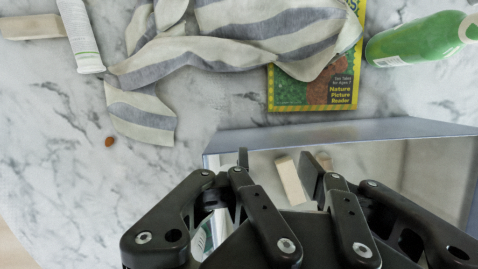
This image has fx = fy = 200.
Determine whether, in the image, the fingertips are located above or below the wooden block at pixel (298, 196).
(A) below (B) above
B
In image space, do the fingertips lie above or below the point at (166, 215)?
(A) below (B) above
B
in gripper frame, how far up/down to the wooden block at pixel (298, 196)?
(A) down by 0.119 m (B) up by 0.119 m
A
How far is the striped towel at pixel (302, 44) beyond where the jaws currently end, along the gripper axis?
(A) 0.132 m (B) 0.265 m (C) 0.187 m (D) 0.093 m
A
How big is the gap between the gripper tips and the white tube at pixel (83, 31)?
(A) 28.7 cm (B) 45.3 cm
A
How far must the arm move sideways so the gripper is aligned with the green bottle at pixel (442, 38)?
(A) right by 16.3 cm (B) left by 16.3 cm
A
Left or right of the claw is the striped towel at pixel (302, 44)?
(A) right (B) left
A
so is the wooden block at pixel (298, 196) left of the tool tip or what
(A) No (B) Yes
A
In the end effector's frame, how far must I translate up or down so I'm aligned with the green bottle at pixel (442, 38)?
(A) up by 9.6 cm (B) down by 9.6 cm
A
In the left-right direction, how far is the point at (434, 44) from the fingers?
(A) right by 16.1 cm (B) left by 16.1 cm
A
